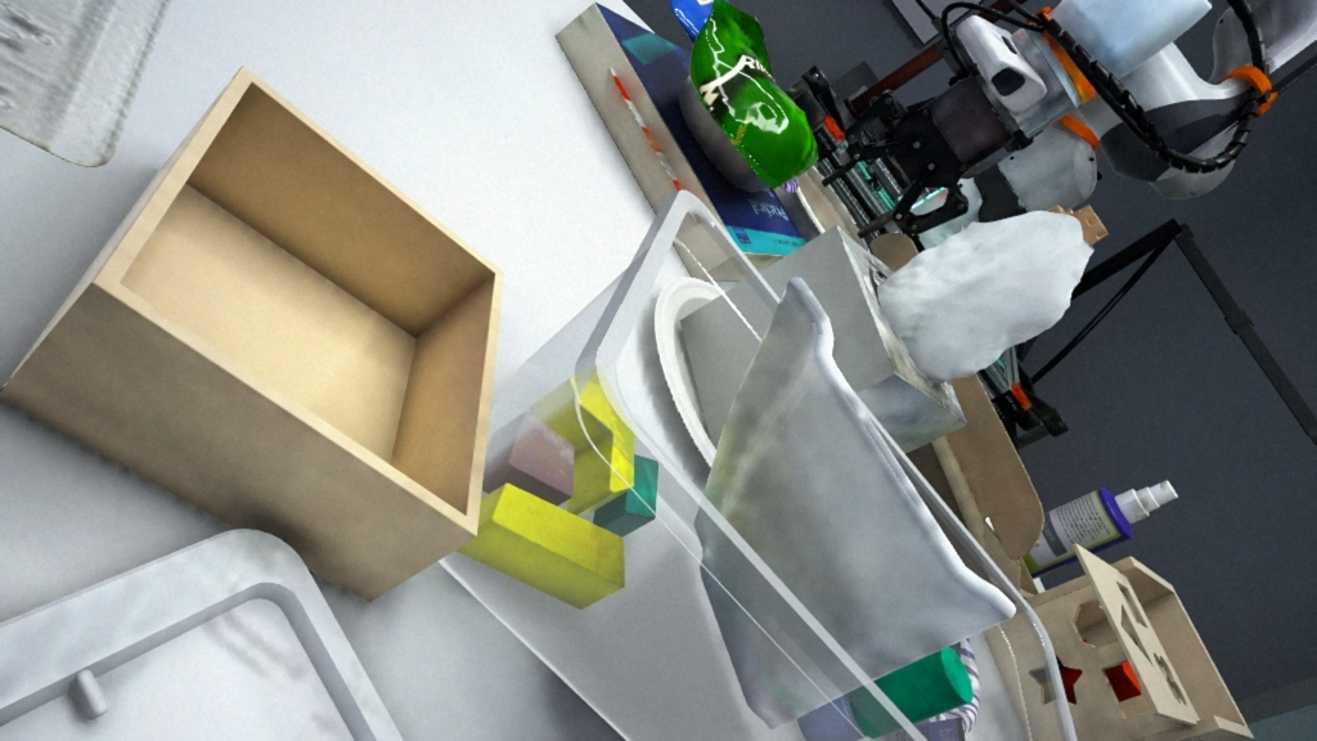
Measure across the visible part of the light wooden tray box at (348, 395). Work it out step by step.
Real span ≈ 13.3 cm
Edge pixels: (117, 228), (481, 491)
Apparent span = sqrt((481 - 117)^2 + (491 - 228)^2) = 449 px
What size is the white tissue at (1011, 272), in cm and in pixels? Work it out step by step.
Real span ≈ 12.3 cm
Edge pixels: (903, 341), (1081, 228)
Apparent span = sqrt((1081 - 903)^2 + (341 - 228)^2) = 211 px
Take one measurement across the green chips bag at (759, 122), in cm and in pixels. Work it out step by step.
Real span ≈ 13.6 cm
Edge pixels: (707, 18), (789, 180)
Apparent span = sqrt((789 - 707)^2 + (180 - 18)^2) = 182 px
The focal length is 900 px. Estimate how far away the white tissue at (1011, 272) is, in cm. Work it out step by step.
Distance = focal length * real span / apparent span = 900 * 12.3 / 211 = 52.5 cm
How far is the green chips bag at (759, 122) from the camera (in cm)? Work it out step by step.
Distance = focal length * real span / apparent span = 900 * 13.6 / 182 = 67.3 cm
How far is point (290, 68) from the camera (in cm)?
44.9
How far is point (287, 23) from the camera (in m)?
0.47
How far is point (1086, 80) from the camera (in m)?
0.78
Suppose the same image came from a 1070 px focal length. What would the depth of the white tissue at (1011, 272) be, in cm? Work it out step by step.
Distance = focal length * real span / apparent span = 1070 * 12.3 / 211 = 62.4 cm
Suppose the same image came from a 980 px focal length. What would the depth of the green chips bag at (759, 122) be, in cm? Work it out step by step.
Distance = focal length * real span / apparent span = 980 * 13.6 / 182 = 73.2 cm
